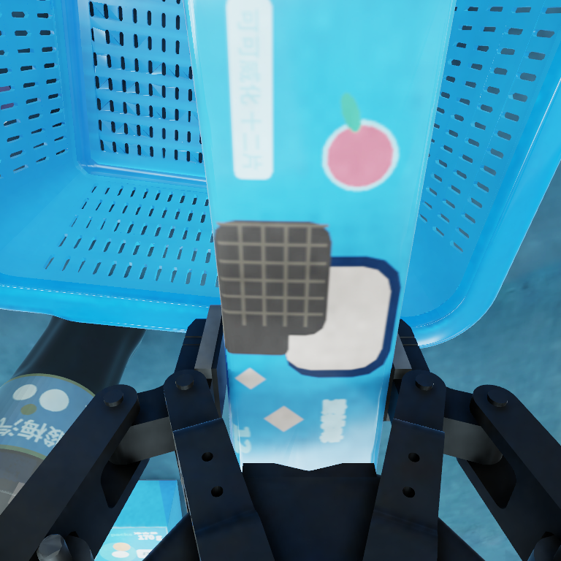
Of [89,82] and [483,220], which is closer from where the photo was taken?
[483,220]

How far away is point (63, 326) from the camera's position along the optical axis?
10.83 inches

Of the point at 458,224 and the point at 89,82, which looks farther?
the point at 89,82

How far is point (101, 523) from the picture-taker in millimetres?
110

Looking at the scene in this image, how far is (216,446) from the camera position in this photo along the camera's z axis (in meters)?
0.10

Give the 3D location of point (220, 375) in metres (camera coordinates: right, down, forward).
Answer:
(-0.019, 0.030, 0.141)

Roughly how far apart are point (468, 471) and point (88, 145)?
0.26 m

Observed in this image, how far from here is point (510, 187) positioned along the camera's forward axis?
188 millimetres

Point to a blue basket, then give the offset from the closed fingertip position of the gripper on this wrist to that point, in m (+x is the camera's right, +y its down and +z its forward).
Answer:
[47,204], offset (-0.136, -0.061, 0.082)

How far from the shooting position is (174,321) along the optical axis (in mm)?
220

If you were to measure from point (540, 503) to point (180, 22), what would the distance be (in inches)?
10.25

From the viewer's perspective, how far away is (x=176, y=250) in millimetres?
242

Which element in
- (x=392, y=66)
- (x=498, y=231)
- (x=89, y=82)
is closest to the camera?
(x=392, y=66)

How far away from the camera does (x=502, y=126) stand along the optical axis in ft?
0.64

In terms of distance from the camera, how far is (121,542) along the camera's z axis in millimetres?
426

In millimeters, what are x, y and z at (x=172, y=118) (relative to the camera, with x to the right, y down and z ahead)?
(-64, -96, 267)

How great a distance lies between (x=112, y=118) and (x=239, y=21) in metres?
0.21
